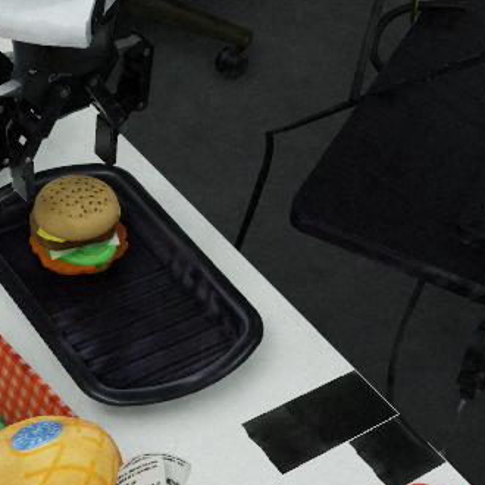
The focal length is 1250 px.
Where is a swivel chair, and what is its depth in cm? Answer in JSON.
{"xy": [159, 6], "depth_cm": 247.5}
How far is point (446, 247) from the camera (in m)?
1.055
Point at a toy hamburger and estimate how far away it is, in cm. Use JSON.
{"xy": [80, 206], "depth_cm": 95.2}
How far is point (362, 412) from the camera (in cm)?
91.8
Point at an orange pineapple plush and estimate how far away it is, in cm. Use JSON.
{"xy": [46, 462], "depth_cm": 69.4}
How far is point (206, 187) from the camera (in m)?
2.254
